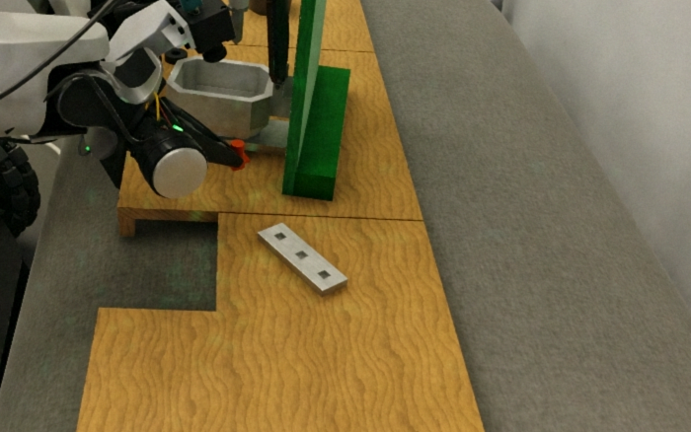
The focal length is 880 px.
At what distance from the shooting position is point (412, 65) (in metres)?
0.981

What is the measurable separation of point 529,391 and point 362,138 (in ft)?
0.958

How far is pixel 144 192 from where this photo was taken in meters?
0.700

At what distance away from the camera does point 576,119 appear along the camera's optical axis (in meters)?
1.268

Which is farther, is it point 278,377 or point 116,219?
point 116,219

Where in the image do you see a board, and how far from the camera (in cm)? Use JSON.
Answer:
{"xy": [239, 382], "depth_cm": 55.4}

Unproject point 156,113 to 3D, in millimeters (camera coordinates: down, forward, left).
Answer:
(-70, 589, 129)

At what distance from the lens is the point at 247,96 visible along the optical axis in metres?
0.794

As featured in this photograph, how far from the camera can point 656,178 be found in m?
1.046

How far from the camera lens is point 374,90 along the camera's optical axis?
88.8cm

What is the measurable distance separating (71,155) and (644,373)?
0.544 metres

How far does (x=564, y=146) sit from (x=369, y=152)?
24.1 centimetres

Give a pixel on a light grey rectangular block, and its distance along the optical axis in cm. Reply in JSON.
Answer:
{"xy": [331, 279], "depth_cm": 63.4}

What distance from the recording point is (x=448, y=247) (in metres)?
0.723

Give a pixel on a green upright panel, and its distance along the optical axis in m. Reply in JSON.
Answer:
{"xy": [311, 172], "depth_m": 0.711}

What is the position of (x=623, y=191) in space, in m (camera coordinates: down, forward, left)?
(-0.031, 1.125, -0.341)

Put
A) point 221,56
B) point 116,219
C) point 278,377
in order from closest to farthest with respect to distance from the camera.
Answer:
point 278,377 < point 221,56 < point 116,219

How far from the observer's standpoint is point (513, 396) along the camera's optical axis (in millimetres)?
609

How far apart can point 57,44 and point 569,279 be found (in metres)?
0.436
